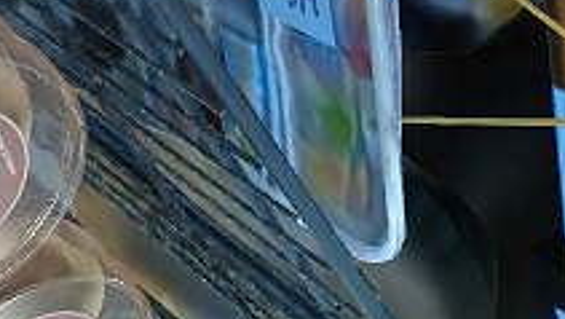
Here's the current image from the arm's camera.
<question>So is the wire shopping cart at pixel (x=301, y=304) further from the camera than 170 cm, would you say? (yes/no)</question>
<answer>No.</answer>
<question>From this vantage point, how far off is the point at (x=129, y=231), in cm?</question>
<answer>124.3 cm.</answer>
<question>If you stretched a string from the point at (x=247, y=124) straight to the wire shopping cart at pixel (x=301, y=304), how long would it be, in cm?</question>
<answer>19.7 cm.</answer>
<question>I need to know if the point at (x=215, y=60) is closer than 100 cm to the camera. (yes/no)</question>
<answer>Yes.</answer>
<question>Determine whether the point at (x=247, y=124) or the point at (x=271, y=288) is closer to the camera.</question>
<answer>The point at (x=247, y=124).</answer>
